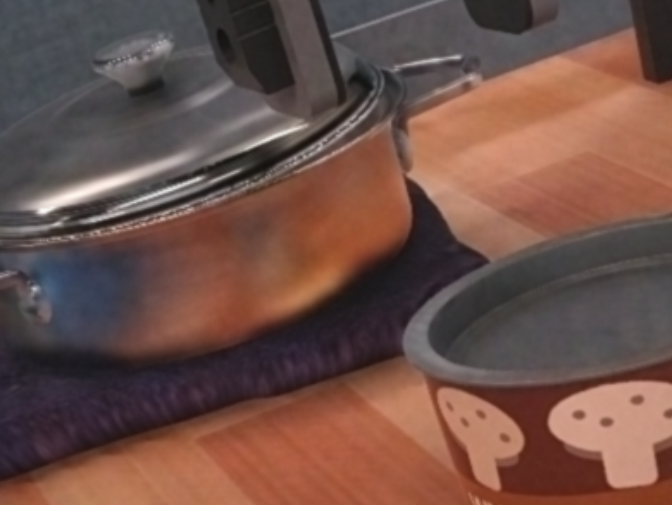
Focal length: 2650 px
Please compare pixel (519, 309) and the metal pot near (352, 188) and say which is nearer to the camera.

Pixel (519, 309)

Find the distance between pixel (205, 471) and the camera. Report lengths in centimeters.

47.4 cm

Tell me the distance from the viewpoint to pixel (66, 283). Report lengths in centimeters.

49.6 cm

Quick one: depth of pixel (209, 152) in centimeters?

48.9 cm

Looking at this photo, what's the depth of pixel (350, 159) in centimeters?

50.3 cm

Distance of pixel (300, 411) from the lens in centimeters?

49.0 cm

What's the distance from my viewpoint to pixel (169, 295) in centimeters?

49.1 cm

